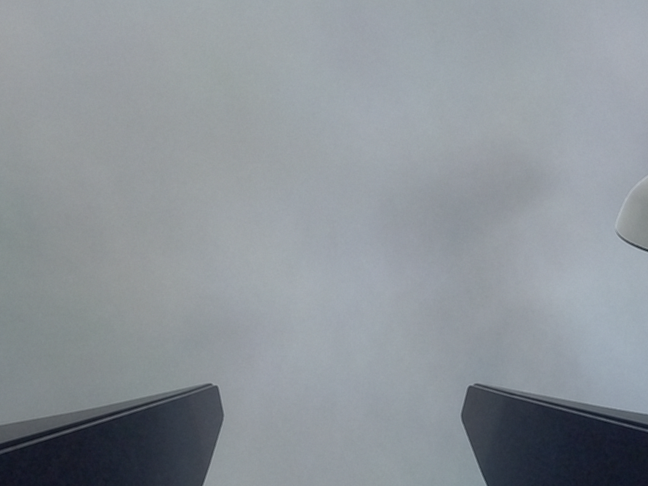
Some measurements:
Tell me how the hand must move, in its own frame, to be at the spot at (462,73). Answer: You'd move 95 mm to the right, 68 mm up and 233 mm forward.
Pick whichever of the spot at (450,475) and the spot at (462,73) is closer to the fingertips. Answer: The spot at (450,475) is the nearer one.
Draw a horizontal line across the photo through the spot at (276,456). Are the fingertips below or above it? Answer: The fingertips appear above the spot at (276,456) in the photo.
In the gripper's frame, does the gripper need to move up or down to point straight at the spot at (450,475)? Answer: Go down.
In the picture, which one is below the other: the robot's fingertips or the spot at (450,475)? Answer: The spot at (450,475) appears below the robot's fingertips in the picture.
